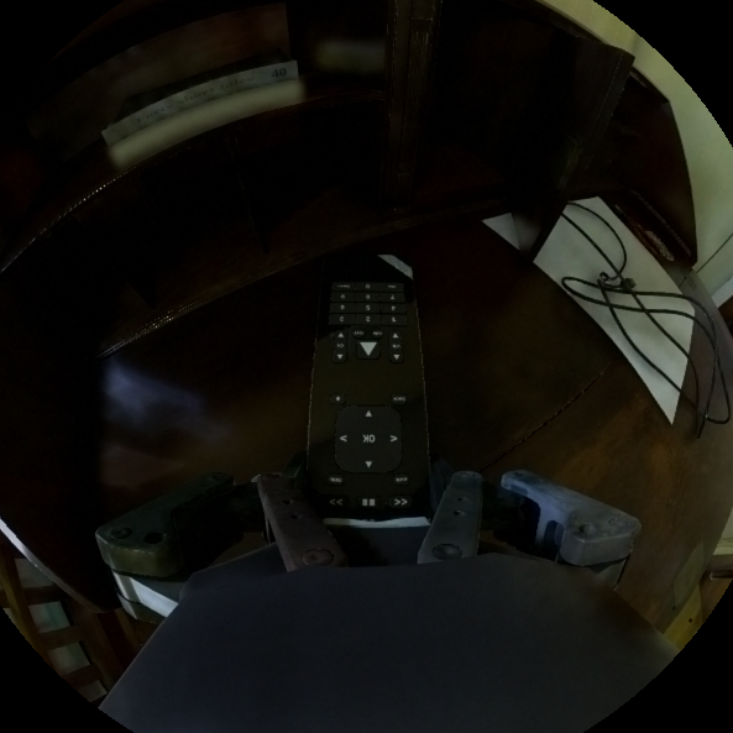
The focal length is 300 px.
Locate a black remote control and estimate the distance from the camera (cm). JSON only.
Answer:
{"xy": [381, 361], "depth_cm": 15.0}

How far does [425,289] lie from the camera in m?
0.242

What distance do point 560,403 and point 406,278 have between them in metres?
0.159

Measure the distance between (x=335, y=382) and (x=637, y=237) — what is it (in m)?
0.529

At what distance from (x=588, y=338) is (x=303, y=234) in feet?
0.957

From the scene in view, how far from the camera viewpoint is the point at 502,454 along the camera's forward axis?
188 mm

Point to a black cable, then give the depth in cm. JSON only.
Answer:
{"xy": [603, 275], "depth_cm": 22.9}

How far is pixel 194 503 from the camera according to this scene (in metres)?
0.073

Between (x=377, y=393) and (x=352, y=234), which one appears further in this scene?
(x=352, y=234)

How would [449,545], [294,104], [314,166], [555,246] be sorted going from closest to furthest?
[449,545] → [294,104] → [555,246] → [314,166]

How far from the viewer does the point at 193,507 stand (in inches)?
2.84

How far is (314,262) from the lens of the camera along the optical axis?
0.252 meters

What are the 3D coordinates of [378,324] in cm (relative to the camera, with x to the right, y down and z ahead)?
(0.7, -2.2, 15.8)

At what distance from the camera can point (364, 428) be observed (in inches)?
5.29

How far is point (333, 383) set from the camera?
14.4cm

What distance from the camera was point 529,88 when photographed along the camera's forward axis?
0.636 ft

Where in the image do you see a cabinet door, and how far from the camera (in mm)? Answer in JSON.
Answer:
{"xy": [545, 182], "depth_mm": 197}

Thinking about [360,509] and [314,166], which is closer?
[360,509]

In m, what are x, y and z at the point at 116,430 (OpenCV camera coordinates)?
(-0.209, 0.055, 0.184)

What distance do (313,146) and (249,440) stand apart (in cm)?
38.2
